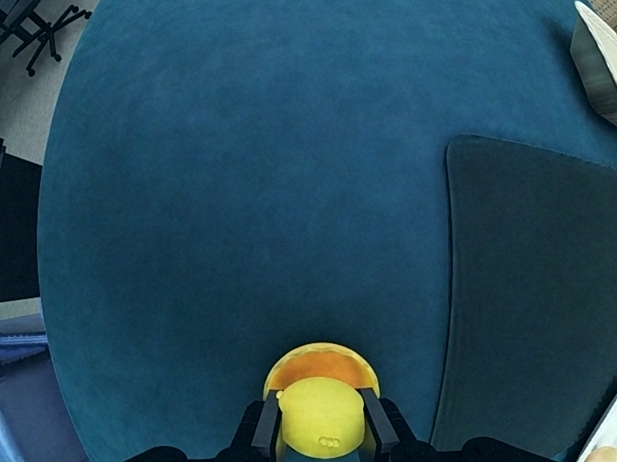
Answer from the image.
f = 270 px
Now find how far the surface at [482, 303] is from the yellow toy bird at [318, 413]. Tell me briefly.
roughly 93 millimetres
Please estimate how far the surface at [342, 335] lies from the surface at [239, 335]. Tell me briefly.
Just about 46 millimetres.
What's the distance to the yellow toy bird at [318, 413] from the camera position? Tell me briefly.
Estimated at 67 millimetres.
